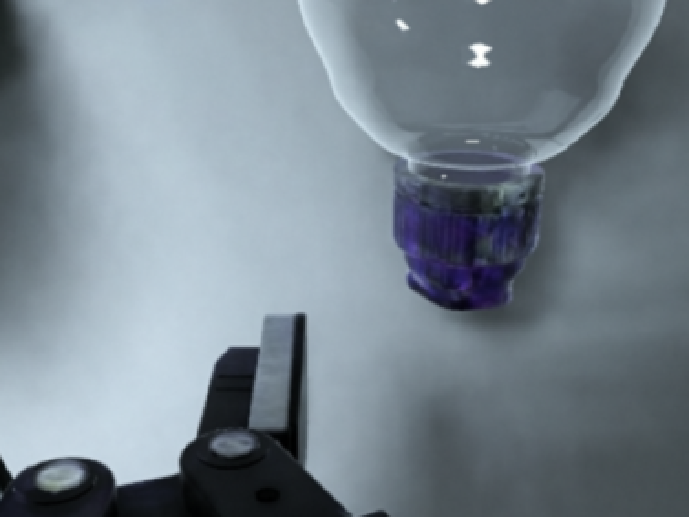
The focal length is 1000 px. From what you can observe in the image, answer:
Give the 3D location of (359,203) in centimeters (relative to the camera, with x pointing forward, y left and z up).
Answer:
(25.5, -0.4, 1.4)

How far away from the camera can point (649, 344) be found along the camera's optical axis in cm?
26.9

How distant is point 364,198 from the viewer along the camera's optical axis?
25.4 cm

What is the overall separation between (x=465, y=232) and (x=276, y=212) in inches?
2.65

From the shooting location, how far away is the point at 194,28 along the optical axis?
0.239m

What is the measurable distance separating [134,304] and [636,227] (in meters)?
0.132

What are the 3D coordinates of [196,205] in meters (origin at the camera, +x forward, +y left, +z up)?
(0.255, 0.038, 0.014)

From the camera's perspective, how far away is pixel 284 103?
246 millimetres

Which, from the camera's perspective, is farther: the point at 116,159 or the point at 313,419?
the point at 313,419

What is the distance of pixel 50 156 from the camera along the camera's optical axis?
0.251m

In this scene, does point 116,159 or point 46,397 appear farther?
point 46,397

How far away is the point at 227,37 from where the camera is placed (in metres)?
0.240

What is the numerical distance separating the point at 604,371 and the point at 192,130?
0.126 m

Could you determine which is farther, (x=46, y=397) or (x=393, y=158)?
(x=46, y=397)

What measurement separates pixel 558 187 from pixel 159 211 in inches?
3.99

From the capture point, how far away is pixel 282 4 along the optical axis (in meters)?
0.237

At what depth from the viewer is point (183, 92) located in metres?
0.245

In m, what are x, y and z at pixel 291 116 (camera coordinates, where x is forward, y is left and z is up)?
(0.247, 0.013, 0.035)

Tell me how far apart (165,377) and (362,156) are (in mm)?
81

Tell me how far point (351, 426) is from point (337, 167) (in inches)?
2.91

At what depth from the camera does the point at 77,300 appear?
10.42 inches
